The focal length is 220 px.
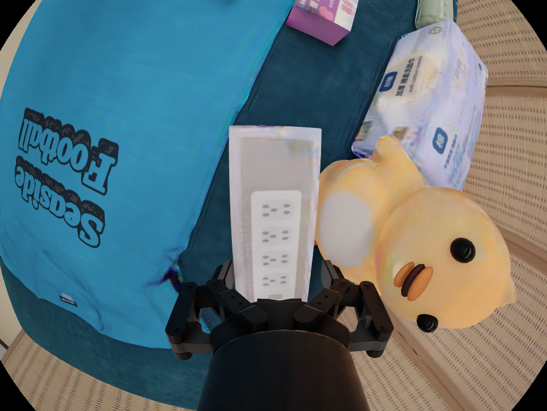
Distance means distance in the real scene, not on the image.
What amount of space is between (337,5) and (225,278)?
11.53 inches

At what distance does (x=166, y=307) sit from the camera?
0.863ft

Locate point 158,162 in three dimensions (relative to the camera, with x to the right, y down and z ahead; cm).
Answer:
(-12.6, -4.7, 21.2)

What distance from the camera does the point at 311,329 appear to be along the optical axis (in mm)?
109

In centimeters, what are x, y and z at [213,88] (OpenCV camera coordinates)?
(-6.4, -12.4, 20.1)

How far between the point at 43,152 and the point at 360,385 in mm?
395

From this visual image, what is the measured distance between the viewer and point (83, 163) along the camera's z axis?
0.190 metres

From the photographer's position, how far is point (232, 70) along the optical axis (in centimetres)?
19.8

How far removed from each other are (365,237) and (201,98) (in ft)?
0.680

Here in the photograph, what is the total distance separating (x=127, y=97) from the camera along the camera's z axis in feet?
0.600

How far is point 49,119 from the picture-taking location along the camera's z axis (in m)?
0.160

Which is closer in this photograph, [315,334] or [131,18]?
[315,334]

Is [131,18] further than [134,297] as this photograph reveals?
No

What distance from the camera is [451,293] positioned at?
76mm

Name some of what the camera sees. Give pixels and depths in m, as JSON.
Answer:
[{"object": "yellow-orange toy", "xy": [459, 279], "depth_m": 0.074}, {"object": "power strip box", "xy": [258, 167], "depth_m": 0.175}]

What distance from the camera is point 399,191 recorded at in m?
0.140

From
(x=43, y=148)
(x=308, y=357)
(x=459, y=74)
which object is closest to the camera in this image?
(x=308, y=357)

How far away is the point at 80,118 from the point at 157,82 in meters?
0.113
